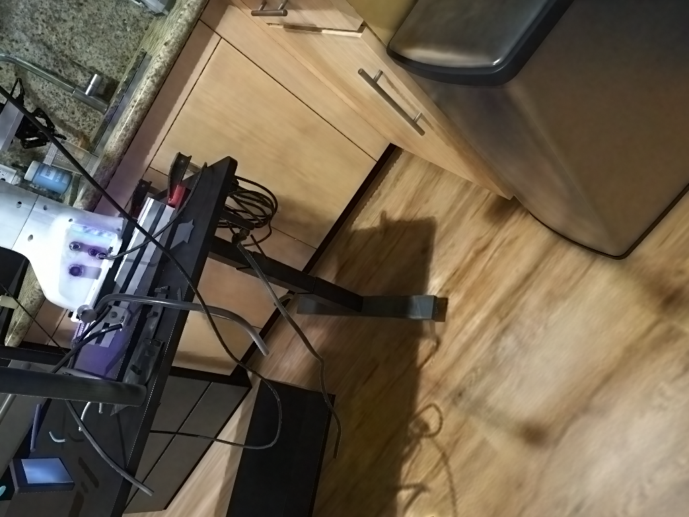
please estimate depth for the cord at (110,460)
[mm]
around 530 mm
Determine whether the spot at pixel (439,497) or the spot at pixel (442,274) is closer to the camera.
the spot at pixel (439,497)
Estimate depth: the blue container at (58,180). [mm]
around 1354 mm
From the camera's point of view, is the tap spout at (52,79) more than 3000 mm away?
no
